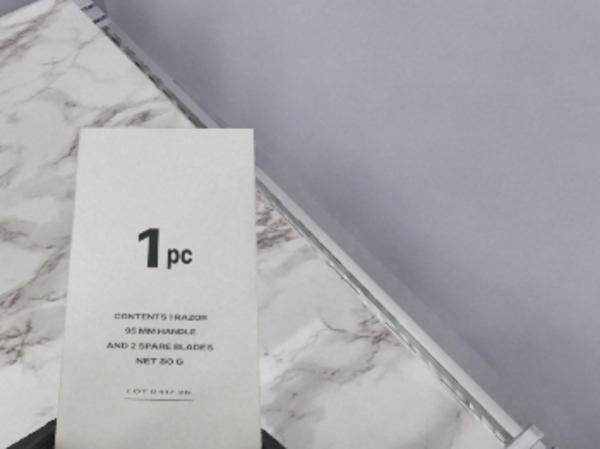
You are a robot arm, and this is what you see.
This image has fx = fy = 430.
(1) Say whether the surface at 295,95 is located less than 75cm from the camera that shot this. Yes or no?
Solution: Yes
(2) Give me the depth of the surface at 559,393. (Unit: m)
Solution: Looks like 0.363m.
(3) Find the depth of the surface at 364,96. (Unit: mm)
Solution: Roughly 361mm from the viewpoint.
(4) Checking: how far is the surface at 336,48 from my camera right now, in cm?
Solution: The depth is 35.8cm.
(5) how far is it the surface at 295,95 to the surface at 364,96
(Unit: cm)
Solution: It comes to 7.3cm.
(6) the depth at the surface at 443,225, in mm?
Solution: 366mm, roughly.
